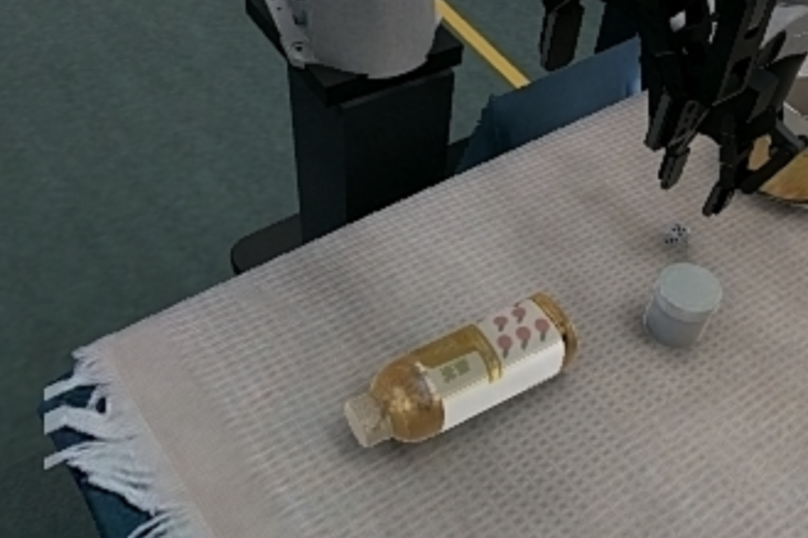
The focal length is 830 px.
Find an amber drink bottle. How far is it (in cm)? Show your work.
Position in the image: (492, 369)
Edge pixels: (385, 412), (569, 320)
Apparent size = sqrt((569 - 385)^2 + (412 - 320)^2) = 206 px
Real size: about 15.6 cm
Distance = focal length * real size / apparent size = 830 * 15.6 / 206 = 62.9 cm
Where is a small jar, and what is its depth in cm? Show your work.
Position in the image: (654, 323)
Edge pixels: (643, 315), (699, 338)
Apparent size = sqrt((699 - 643)^2 + (338 - 315)^2) = 61 px
Real size: about 4.8 cm
Distance = focal length * real size / apparent size = 830 * 4.8 / 61 = 65.3 cm
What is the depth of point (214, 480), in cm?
58.3
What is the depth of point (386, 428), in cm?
57.6
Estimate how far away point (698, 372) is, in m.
0.67
